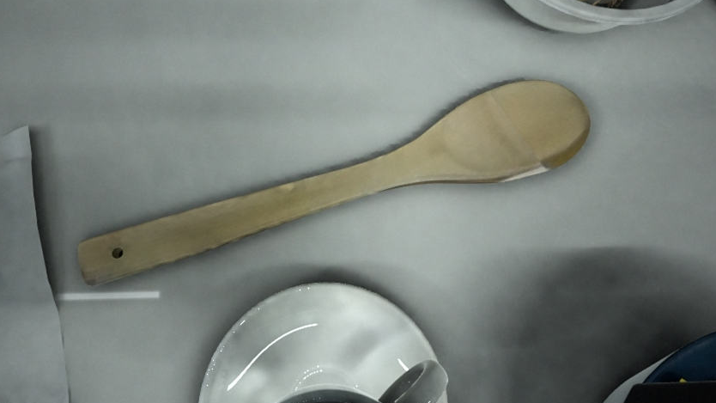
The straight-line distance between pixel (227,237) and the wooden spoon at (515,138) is 0.178 metres.
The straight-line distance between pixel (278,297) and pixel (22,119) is 0.185 metres.
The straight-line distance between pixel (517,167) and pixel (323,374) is 0.160 metres.
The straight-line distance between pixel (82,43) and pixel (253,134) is 0.120 metres.
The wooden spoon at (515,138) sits 0.268 metres from the camera.
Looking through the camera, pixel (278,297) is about 0.225 metres away.
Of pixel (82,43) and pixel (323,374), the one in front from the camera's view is pixel (323,374).
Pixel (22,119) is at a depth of 0.256 metres.
